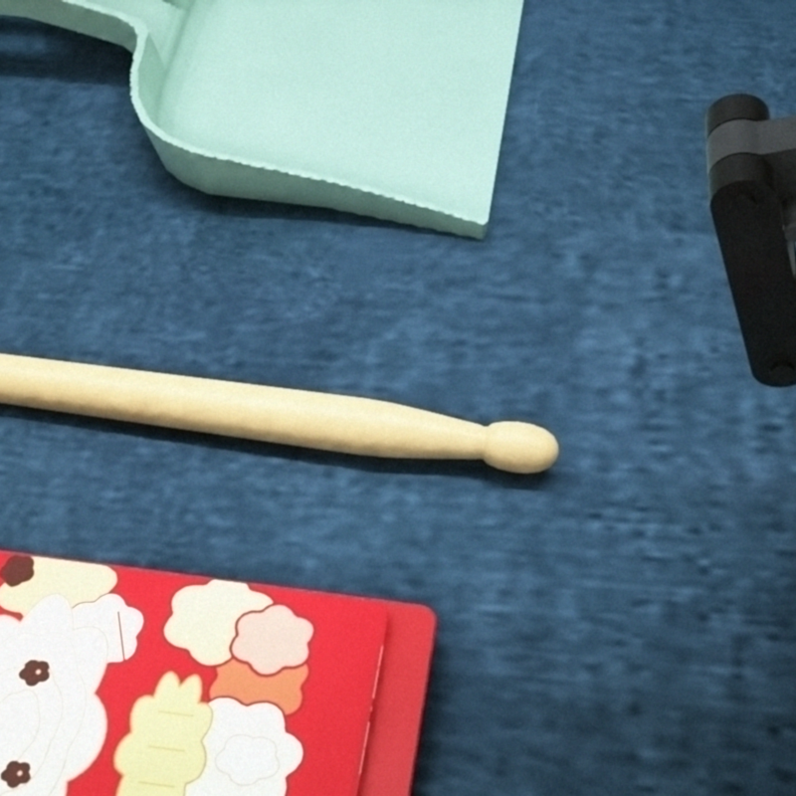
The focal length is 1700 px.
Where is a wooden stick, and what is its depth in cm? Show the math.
Pixel: (390, 426)
Endpoints: (169, 426), (177, 375)
Size in pixels = sqrt((177 - 169)^2 + (426 - 375)^2) = 52 px
Actual size: about 1.6 cm
Distance = focal length * actual size / size in pixels = 1700 * 1.6 / 52 = 52.3 cm
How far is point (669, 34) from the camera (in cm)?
62.5
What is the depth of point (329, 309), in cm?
54.7
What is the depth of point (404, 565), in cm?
48.4
